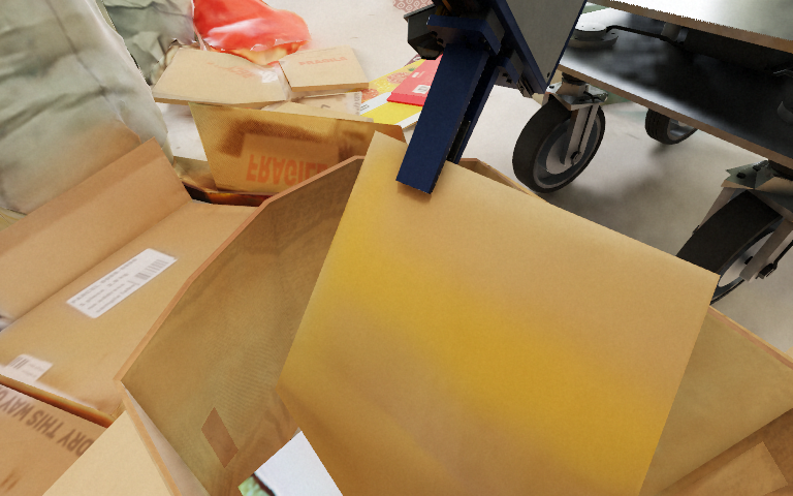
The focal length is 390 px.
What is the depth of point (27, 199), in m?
0.632
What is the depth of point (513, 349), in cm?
20.8
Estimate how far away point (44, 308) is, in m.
0.551
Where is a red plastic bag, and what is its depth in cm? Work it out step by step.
Pixel: (262, 23)
Endpoints: (198, 32), (308, 32)
Size in pixels = 308 - 198 = 110 px
Real size ~ 40.9 cm
Distance from the camera = focal length * real size / size in pixels = 390 * 40.9 / 110 = 145.0 cm
